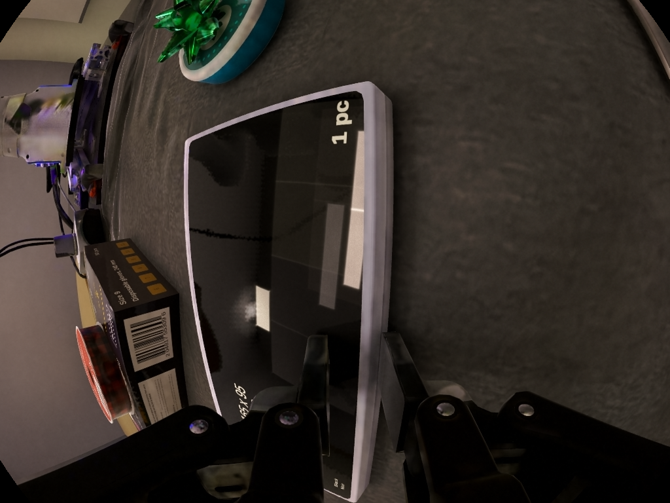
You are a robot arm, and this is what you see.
Along the camera's viewing axis, the green gift bow at <196, 31> is 4.0 inches out.
From the camera's viewpoint, the closer of point <373, 459> and the black glove box at <114, 286> is point <373, 459>.
Measured from the camera, point <252, 296> is 4.3 inches away.
